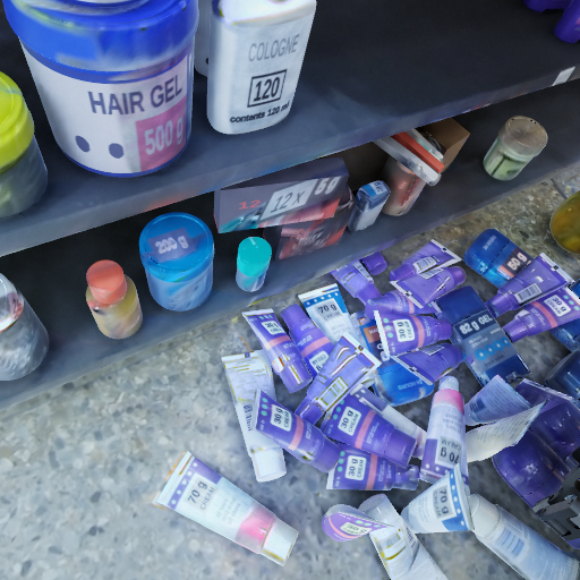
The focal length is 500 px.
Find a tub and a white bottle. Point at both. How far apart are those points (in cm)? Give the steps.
Tub: at (196, 291), depth ≈ 44.7 cm
White bottle: at (248, 86), depth ≈ 29.1 cm
Offset across the image ≈ 13.2 cm
Depth offset = 44.7 - 29.1 = 15.6 cm
Straight-line distance = √(offset across the image² + depth offset²) = √(13.2² + 15.6²) = 20.4 cm
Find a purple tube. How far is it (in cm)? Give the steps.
Location: (538, 278)
Edge pixels: (486, 301), (559, 266)
Apparent size = √((559 - 486)² + (301 - 266)²) = 81 px
Actual size ≈ 9.8 cm
Depth = focal length · actual size / apparent size = 500 · 9.8 / 81 = 60.5 cm
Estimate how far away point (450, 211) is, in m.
0.584
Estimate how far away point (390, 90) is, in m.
0.375
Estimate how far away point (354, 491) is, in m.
0.487
